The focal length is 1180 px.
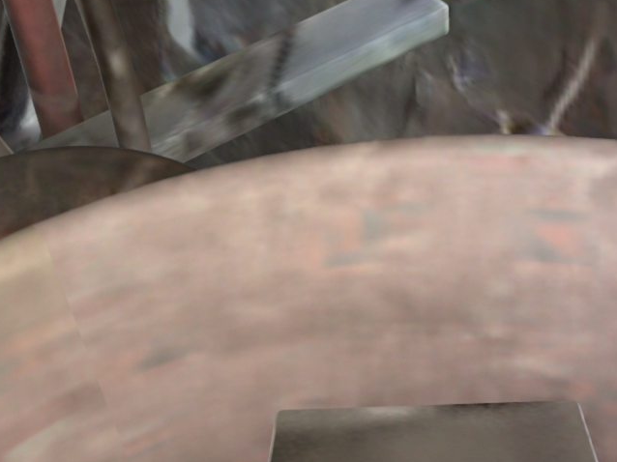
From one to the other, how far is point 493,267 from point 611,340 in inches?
1.46

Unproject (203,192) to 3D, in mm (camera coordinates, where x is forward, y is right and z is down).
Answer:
(272, -24, -9)

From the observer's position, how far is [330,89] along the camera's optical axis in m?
1.13

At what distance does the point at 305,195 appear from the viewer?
10.90 inches

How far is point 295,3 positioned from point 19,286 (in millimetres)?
1626

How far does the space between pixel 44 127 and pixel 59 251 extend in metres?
0.89

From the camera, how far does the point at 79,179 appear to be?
52.7cm

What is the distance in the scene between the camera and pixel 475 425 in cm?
25.0

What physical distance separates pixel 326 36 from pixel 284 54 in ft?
0.15

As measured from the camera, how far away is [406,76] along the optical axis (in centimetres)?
167.0

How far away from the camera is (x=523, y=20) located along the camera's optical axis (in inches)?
54.68

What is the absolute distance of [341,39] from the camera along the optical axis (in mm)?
1137

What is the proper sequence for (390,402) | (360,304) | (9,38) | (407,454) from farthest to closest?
(9,38) → (390,402) → (360,304) → (407,454)

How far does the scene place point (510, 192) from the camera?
0.903 feet

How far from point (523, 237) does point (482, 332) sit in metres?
0.03

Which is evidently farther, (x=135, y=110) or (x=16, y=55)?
(x=16, y=55)

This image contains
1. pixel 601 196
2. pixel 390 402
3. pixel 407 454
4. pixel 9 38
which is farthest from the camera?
pixel 9 38

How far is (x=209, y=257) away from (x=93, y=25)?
647 mm

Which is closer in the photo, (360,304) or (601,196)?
(601,196)

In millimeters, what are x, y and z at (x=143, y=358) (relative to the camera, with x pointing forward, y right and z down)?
(292, -41, 31)

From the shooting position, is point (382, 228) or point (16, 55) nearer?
point (382, 228)

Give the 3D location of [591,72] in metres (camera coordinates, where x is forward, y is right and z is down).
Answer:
(1.329, 0.321, -0.179)

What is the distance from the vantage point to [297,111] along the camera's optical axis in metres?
2.02
